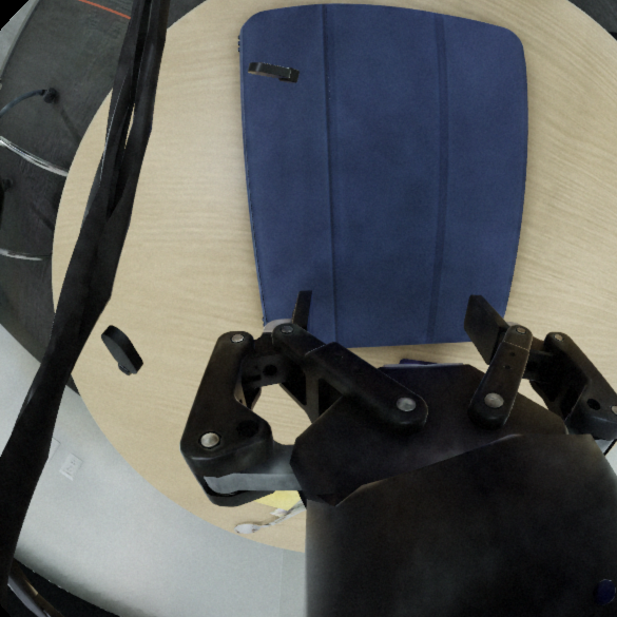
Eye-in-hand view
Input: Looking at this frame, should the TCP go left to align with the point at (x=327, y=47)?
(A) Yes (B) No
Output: A
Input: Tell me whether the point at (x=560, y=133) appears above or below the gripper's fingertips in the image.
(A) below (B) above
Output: B
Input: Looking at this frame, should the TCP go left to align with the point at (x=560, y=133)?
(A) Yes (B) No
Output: B
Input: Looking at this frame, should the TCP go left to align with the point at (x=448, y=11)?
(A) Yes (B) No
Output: B
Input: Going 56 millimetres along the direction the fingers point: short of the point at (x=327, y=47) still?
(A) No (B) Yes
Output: A
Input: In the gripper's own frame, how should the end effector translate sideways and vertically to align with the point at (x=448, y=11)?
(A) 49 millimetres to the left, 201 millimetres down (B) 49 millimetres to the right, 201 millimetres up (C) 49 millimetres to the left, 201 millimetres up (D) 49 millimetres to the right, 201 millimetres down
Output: B
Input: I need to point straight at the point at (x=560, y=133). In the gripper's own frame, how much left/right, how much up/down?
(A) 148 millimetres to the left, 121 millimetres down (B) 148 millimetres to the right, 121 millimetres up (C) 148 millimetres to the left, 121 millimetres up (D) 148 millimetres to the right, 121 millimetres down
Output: B
